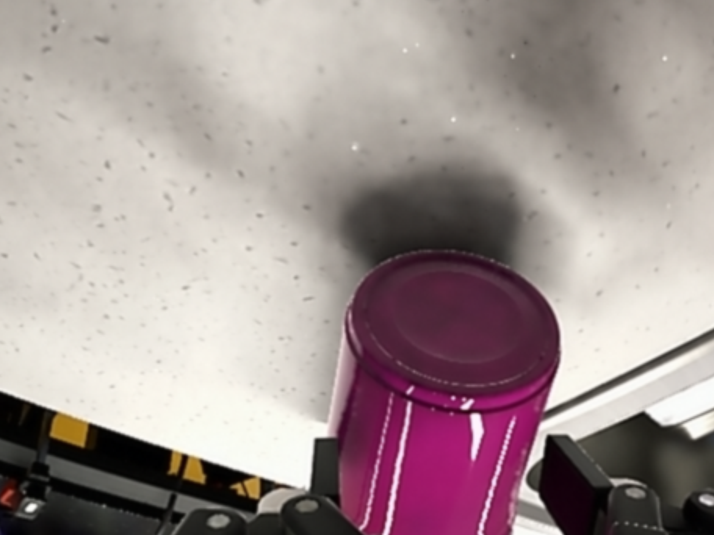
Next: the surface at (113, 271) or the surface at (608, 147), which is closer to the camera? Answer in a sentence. Comparing how far the surface at (113, 271) and the surface at (608, 147) are from the camera, the nearer is the surface at (608, 147).
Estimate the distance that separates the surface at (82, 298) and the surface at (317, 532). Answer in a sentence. The actual distance between the surface at (82, 298) and the surface at (317, 532) is close to 12.5 centimetres.
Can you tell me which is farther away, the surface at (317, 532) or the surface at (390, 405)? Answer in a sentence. Ranking the surface at (317, 532) and the surface at (390, 405) by depth, the farther comes out as the surface at (390, 405).
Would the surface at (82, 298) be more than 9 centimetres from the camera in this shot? yes
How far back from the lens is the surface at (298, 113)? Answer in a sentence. From the viewpoint of this photo, the surface at (298, 113) is 13.8 centimetres away.
